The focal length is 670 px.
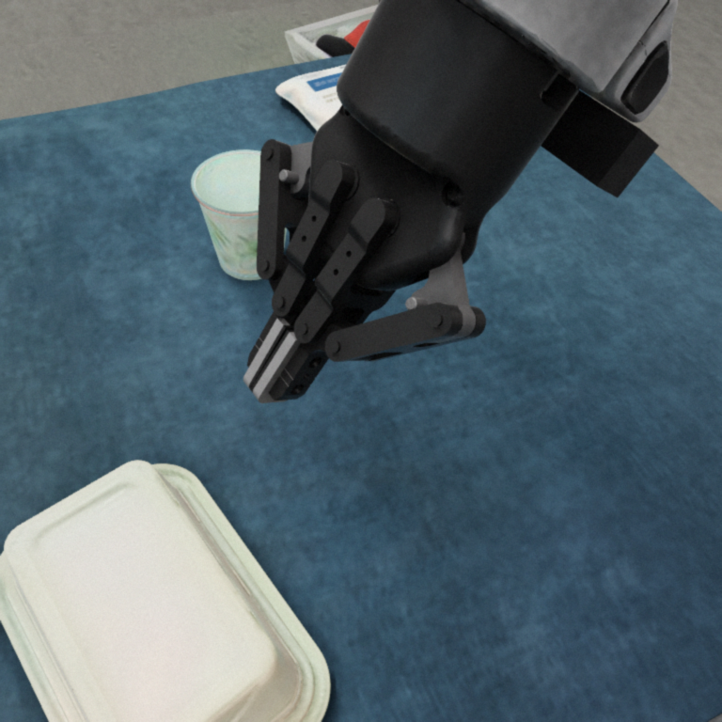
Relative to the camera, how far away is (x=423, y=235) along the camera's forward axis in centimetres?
23.7

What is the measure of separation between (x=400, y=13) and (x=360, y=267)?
0.281 ft

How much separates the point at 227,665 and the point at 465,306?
0.20 meters

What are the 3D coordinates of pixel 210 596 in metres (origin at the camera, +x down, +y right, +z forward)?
(0.117, -0.075, 0.332)

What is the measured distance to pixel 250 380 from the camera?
0.29 metres

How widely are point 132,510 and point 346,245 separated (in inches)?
7.89

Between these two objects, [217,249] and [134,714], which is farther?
[217,249]

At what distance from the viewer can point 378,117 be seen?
21.7 cm

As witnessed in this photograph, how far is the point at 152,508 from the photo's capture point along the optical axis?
1.177 feet

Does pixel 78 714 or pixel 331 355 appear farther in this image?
pixel 78 714

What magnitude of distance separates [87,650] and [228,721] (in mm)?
74

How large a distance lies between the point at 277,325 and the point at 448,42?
0.13m

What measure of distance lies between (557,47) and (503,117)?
0.03 metres

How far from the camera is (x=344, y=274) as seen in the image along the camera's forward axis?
25.2 centimetres

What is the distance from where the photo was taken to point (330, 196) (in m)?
0.25

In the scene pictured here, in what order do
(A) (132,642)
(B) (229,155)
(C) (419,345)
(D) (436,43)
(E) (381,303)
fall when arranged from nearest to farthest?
1. (D) (436,43)
2. (C) (419,345)
3. (E) (381,303)
4. (A) (132,642)
5. (B) (229,155)

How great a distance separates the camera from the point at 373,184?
251 mm

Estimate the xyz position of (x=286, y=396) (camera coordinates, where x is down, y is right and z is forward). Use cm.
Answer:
(1.5, -3.3, 29.1)

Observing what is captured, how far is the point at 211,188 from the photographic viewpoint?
527 millimetres

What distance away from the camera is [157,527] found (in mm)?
352

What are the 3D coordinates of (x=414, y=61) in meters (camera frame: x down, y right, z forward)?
(-0.093, 0.017, 0.208)

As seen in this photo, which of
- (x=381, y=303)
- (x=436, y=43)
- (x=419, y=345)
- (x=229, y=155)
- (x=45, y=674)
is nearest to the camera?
(x=436, y=43)

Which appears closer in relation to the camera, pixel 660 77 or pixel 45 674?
pixel 660 77
